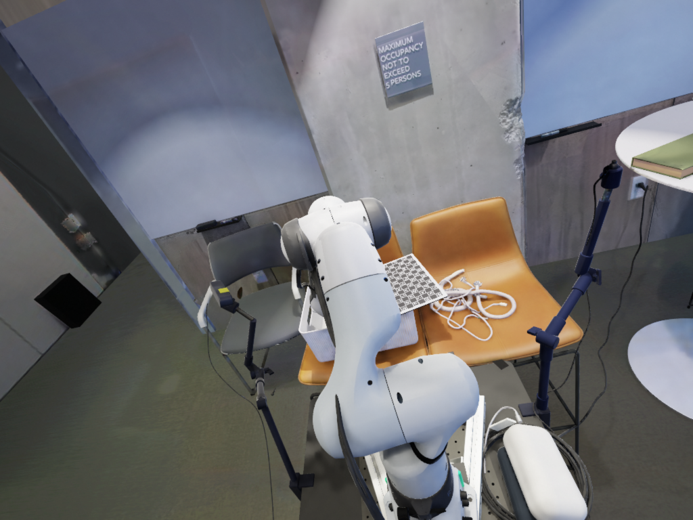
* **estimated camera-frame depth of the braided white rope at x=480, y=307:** 1.23 metres
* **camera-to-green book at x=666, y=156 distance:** 1.02 metres
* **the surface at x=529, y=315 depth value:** 1.15 metres
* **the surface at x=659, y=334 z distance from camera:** 1.70 metres
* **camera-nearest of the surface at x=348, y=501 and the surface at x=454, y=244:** The surface at x=348, y=501
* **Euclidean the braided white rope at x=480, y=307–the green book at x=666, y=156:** 0.69 metres
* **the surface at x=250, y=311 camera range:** 2.10 metres
